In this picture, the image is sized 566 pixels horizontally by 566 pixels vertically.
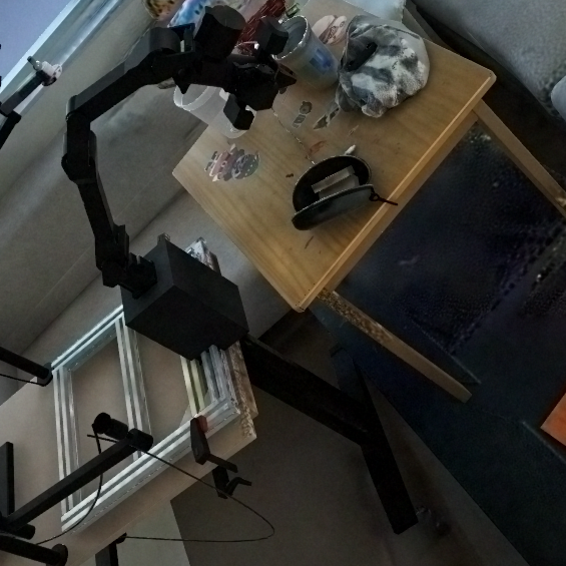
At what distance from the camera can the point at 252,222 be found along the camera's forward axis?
1.679m

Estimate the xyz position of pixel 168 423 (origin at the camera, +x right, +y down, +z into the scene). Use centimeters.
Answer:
(-24.7, 30.3, 194.3)

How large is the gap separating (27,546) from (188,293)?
0.657m

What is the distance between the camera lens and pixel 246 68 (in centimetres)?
144.1

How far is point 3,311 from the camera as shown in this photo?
10.529 feet

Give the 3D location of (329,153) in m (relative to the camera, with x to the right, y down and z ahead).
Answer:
(0.083, -0.233, 1.623)

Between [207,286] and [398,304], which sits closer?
[207,286]

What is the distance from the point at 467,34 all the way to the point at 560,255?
86.9 centimetres

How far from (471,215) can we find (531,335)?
0.367 meters

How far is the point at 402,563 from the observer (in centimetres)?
223.2

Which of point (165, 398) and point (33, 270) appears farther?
point (33, 270)

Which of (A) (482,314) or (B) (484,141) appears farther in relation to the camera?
(B) (484,141)

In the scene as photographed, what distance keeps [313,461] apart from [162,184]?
1.139 meters

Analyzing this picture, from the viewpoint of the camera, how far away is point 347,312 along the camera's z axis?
5.260 ft

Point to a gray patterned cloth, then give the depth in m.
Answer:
(357,90), 1.556 m

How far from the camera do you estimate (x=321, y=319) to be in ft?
7.310

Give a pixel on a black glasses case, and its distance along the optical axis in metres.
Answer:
[341, 204], 1.451 metres

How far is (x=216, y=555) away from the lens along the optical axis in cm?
265.3

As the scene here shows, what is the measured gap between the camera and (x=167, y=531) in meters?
2.836
